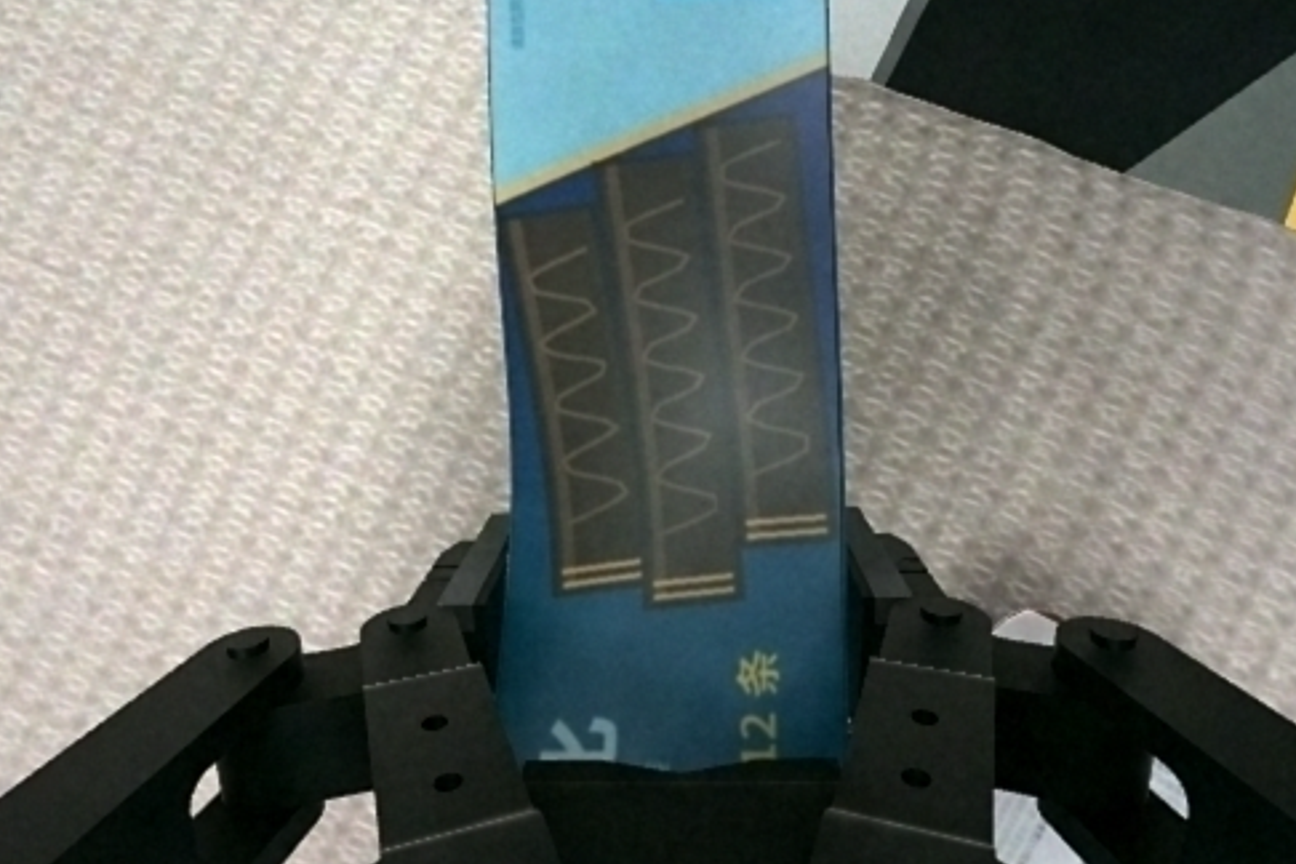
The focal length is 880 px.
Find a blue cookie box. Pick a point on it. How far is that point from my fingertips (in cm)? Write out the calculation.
Where the fingertips would meet: at (673, 570), depth: about 15.2 cm
Blue cookie box: at (689, 633), depth: about 12.1 cm
Forward = object depth - fingertip depth = 12.1 - 15.2 = -3.1 cm
Right of the fingertips: about 0.1 cm
Down from the fingertips: about 0.4 cm
Straight-line distance = sqrt(forward^2 + right^2 + down^2) = sqrt((-3.1)^2 + 0.1^2 + 0.4^2) = 3.1 cm
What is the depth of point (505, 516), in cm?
14.9
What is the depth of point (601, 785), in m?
0.082
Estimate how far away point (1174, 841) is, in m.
0.098
